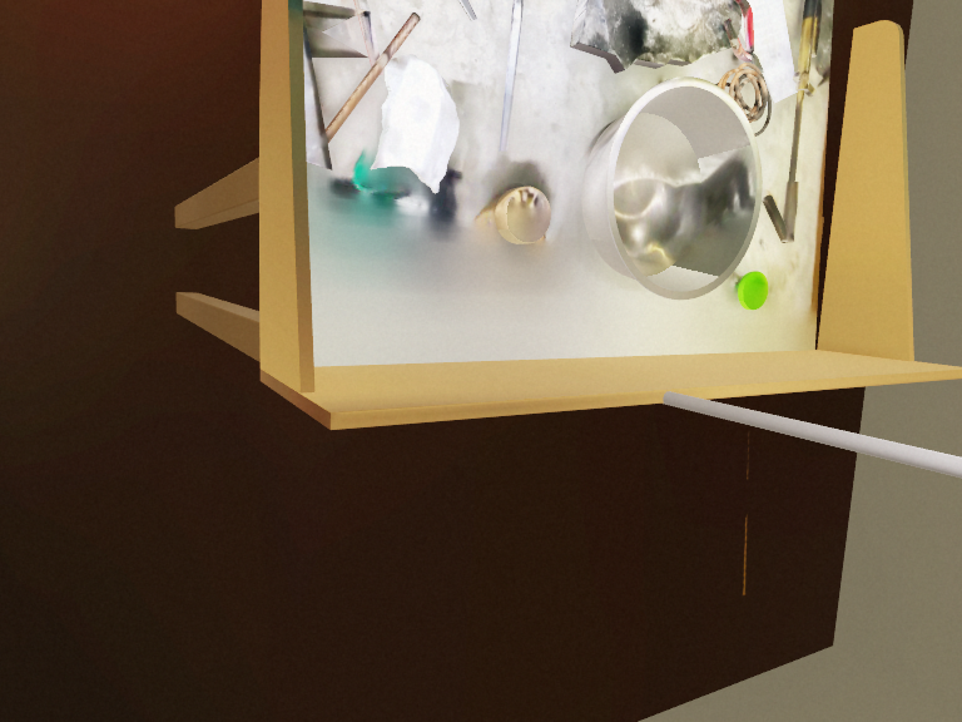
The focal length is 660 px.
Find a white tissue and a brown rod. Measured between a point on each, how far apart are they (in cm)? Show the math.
White tissue: pixel (427, 100), depth: about 63.3 cm
Brown rod: pixel (382, 64), depth: about 61.7 cm
Difference in the image plane: about 5.0 cm
Depth difference = 63.3 - 61.7 = 1.6 cm
Distance = sqrt(difference in the image plane^2 + depth difference^2) = sqrt(5.0^2 + 1.6^2) = 5.2 cm
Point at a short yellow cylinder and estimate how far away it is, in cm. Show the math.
Pixel: (524, 206)
Edges: (494, 215), (551, 215)
Size in pixels = 551 - 494 = 57 px
True size: about 6.3 cm
Distance from the camera = focal length * true size / size in pixels = 660 * 6.3 / 57 = 72.9 cm
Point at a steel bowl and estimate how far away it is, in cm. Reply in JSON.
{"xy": [702, 187], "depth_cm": 81.8}
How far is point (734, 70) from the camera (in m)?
0.812
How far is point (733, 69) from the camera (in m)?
0.813
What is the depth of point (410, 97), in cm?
62.6
